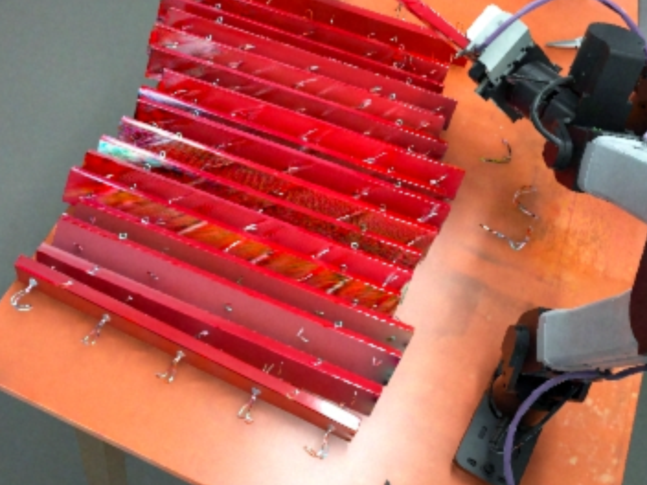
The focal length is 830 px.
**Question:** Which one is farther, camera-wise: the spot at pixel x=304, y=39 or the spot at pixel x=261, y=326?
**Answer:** the spot at pixel x=304, y=39

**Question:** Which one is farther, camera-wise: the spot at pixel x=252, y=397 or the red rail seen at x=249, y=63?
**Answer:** the red rail seen at x=249, y=63

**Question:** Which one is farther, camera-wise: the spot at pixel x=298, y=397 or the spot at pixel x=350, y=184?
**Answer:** the spot at pixel x=350, y=184

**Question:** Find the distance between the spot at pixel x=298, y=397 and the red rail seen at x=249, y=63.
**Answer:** approx. 456 millimetres

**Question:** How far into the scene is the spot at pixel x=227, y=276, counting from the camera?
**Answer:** approx. 930 millimetres

